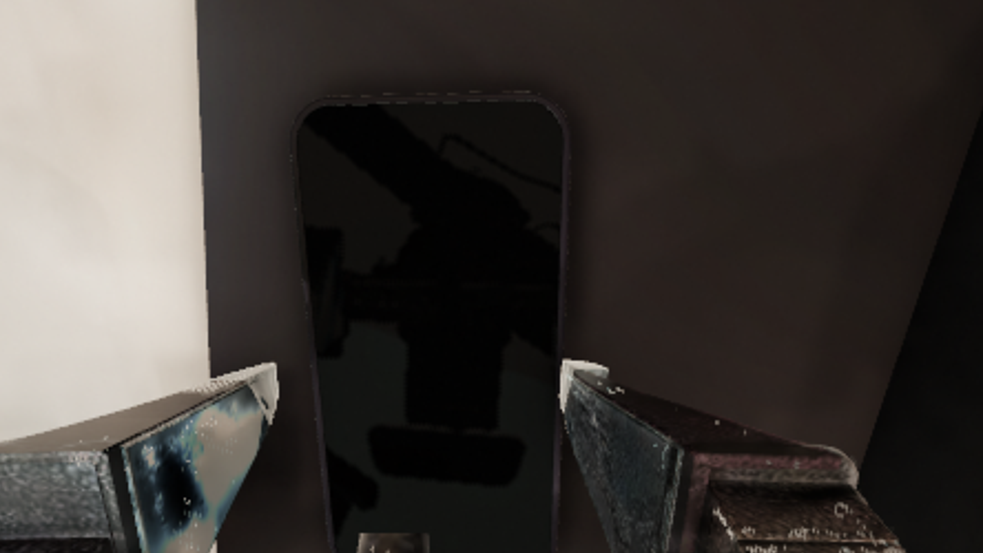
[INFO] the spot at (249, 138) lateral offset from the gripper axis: 5.2 cm left
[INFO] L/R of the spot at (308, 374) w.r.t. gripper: left
